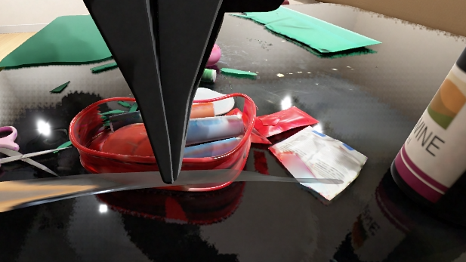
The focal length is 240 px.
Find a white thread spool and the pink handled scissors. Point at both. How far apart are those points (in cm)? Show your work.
White thread spool: at (199, 131), depth ≈ 20.4 cm
Pink handled scissors: at (10, 151), depth ≈ 21.8 cm
Gap across the image ≈ 17.5 cm
Depth gap = 21.8 − 20.4 = 1.4 cm
Straight-line distance = √(gap across the image² + depth gap²) = √(17.5² + 1.4²) = 17.6 cm
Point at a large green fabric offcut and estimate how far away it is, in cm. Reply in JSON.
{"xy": [299, 26], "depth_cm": 56.0}
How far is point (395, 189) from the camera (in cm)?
18.9
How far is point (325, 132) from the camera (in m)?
0.248
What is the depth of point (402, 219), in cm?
16.8
